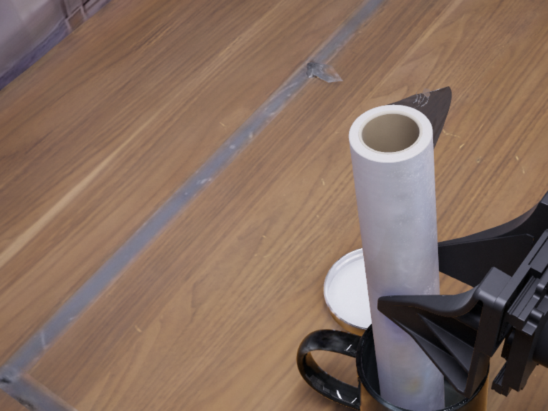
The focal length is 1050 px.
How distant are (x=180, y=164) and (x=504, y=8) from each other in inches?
15.53

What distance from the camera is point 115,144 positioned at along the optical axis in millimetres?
1053

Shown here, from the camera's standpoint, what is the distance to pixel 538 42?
1084mm

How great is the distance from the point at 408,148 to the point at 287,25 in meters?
0.618

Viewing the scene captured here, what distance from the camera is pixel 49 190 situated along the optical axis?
102.0cm

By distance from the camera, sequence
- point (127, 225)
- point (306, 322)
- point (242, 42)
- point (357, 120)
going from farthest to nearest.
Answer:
point (242, 42)
point (127, 225)
point (306, 322)
point (357, 120)

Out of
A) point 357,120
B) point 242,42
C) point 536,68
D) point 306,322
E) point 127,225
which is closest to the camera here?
point 357,120

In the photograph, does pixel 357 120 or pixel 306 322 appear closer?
pixel 357 120

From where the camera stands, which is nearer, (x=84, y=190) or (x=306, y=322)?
(x=306, y=322)

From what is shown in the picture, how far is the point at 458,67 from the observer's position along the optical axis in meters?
1.072

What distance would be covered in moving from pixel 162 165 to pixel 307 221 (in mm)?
165

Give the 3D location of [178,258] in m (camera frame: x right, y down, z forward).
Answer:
(-0.086, 0.048, 0.944)

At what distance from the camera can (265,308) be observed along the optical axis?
895 millimetres

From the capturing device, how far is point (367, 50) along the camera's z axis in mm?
1107

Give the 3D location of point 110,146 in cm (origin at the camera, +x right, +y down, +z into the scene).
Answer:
(-16.4, -5.9, 105.2)

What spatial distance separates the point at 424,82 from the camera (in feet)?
3.487

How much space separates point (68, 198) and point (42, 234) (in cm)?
4.8

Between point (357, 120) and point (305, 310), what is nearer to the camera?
point (357, 120)

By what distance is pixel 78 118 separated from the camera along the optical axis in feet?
3.564

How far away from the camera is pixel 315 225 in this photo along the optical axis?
952mm

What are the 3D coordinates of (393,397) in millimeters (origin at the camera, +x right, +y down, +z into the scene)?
(83, 133, 725)

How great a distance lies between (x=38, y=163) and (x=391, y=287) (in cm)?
52.3

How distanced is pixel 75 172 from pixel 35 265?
11.8 centimetres
